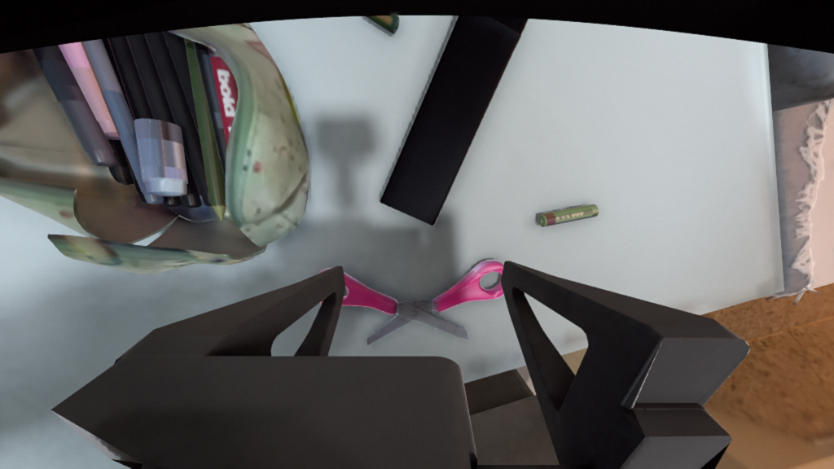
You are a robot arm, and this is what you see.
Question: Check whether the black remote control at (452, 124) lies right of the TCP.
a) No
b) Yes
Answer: b) Yes

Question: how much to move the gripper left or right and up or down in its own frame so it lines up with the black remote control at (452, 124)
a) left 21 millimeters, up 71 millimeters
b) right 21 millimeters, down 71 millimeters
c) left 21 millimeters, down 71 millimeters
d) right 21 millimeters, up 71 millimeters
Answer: d) right 21 millimeters, up 71 millimeters

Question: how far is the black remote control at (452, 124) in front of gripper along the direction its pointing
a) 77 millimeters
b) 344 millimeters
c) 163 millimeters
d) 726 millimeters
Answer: a) 77 millimeters

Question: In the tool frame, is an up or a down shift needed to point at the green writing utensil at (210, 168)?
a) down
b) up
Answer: b) up

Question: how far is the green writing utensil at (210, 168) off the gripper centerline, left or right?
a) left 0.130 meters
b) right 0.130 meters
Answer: a) left 0.130 meters

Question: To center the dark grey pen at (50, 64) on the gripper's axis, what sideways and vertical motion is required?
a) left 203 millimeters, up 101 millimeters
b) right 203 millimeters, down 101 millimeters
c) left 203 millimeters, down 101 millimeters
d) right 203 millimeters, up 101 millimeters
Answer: a) left 203 millimeters, up 101 millimeters

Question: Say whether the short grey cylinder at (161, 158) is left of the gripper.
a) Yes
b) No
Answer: a) Yes

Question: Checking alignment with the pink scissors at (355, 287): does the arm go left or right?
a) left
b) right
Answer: a) left

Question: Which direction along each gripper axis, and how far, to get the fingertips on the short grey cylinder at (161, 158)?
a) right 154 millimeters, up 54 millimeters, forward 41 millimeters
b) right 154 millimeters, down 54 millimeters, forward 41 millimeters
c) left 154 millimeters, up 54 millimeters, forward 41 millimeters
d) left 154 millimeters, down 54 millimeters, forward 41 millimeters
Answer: c) left 154 millimeters, up 54 millimeters, forward 41 millimeters

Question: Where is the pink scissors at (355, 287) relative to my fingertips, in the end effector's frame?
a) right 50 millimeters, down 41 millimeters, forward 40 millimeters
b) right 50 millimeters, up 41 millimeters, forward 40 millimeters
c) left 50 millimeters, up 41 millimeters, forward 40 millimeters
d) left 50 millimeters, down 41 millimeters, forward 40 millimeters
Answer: d) left 50 millimeters, down 41 millimeters, forward 40 millimeters

